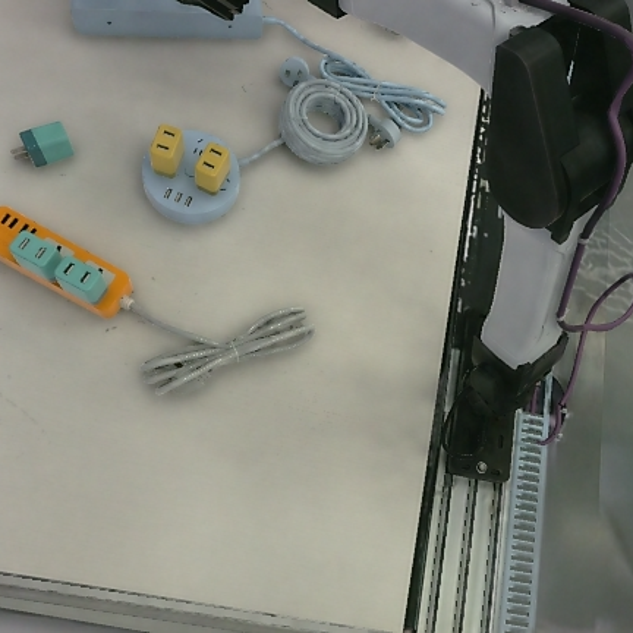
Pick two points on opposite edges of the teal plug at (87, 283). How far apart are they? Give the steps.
Physical size ≈ 5.4 cm
Edges: (57, 266), (105, 294)
Size in the image = √((105 - 57)² + (294 - 266)²) = 56 px
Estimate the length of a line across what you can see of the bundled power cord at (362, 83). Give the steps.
Physical size ≈ 16.4 cm
Edges: (319, 62), (433, 119)
Size in the image = √((433 - 319)² + (119 - 62)²) = 127 px
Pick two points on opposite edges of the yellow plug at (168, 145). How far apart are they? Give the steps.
Physical size ≈ 5.7 cm
Edges: (159, 175), (175, 127)
Size in the image = √((175 - 159)² + (175 - 127)²) = 51 px
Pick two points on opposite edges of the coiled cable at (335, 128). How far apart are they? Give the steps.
Physical size ≈ 10.3 cm
Edges: (311, 162), (357, 98)
Size in the image = √((357 - 311)² + (162 - 98)²) = 79 px
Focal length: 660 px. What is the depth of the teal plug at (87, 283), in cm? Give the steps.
Depth = focal length · physical size / size in the image = 660 · 5.4 / 56 = 63.6 cm
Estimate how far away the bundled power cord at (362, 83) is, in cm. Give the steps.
Depth = focal length · physical size / size in the image = 660 · 16.4 / 127 = 85.2 cm
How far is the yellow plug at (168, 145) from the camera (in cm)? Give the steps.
Depth = focal length · physical size / size in the image = 660 · 5.7 / 51 = 73.8 cm
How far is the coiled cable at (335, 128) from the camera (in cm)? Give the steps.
Depth = focal length · physical size / size in the image = 660 · 10.3 / 79 = 86.1 cm
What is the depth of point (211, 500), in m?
0.685
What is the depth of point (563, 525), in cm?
75.2
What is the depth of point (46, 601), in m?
0.637
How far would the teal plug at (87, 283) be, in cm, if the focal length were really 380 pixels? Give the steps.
Depth = focal length · physical size / size in the image = 380 · 5.4 / 56 = 36.6 cm
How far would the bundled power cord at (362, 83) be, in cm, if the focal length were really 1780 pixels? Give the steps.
Depth = focal length · physical size / size in the image = 1780 · 16.4 / 127 = 229.9 cm
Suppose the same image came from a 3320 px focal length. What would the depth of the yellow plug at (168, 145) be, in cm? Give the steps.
Depth = focal length · physical size / size in the image = 3320 · 5.7 / 51 = 371.1 cm
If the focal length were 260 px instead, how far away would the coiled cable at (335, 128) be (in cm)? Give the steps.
Depth = focal length · physical size / size in the image = 260 · 10.3 / 79 = 33.9 cm
